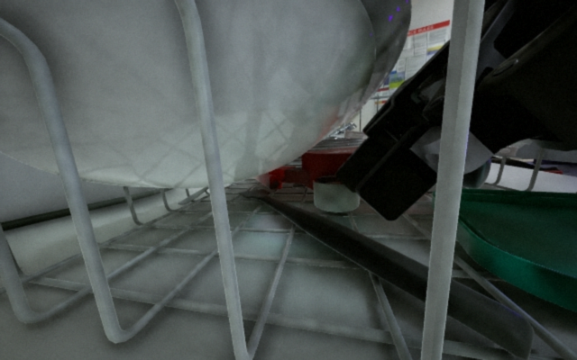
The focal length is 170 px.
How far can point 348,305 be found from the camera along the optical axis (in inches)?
2.82

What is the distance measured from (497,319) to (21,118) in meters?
0.172

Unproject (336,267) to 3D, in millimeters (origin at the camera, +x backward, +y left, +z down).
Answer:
(-94, -27, 48)

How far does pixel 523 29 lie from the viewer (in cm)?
6.2

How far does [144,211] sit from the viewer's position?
8.12 inches

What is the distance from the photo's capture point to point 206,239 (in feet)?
0.434

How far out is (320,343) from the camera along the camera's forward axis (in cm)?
5.9

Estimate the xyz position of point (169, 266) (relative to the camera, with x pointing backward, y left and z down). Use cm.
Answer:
(-10.3, 7.2, 5.3)

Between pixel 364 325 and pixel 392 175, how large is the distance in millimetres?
58

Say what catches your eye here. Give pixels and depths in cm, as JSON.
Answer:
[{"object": "black utensil", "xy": [378, 262], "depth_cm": 7.5}, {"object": "white wire dish rack", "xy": [451, 178], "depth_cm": 2.8}]

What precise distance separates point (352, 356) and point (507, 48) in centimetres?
12.5

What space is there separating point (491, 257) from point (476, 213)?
75 millimetres

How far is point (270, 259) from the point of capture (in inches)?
3.95

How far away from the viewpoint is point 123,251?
12.3cm

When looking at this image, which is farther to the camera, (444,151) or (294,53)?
(294,53)

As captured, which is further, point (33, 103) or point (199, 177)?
point (199, 177)

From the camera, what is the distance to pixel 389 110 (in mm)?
117

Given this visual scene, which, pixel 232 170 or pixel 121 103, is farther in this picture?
pixel 232 170
